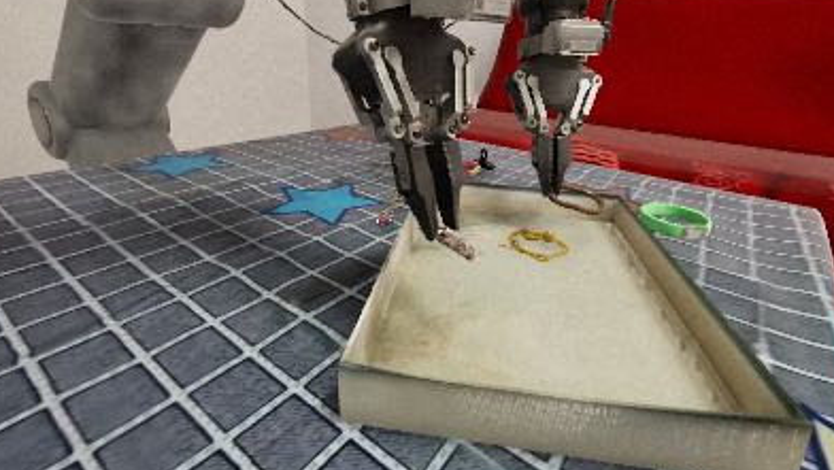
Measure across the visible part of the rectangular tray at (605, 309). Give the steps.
Actual size ≈ 21.7 cm
Edges: (372, 292), (750, 349)
Size in pixels = √((750 - 372)² + (349 - 292)²) = 382 px
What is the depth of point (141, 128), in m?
0.833
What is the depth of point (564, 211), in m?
0.450
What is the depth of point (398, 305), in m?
0.284
